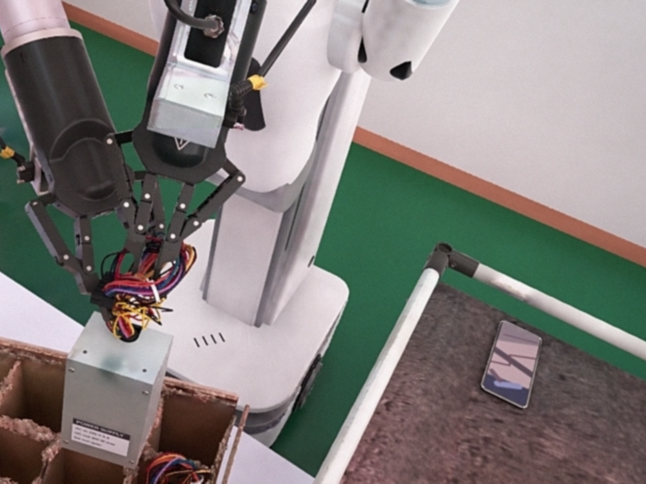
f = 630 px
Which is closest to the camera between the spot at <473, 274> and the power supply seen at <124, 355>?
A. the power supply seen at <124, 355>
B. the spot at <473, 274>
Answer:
A. the power supply seen at <124, 355>
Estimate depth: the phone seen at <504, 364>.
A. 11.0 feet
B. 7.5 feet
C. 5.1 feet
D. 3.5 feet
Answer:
D. 3.5 feet
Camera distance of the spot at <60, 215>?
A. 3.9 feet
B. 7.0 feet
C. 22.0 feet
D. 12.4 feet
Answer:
B. 7.0 feet
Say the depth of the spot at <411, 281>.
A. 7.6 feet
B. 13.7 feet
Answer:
A. 7.6 feet
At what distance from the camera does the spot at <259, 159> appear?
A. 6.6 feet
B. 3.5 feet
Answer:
B. 3.5 feet
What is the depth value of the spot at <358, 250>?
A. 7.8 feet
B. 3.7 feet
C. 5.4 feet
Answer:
A. 7.8 feet
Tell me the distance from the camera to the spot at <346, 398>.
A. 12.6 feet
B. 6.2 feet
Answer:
B. 6.2 feet
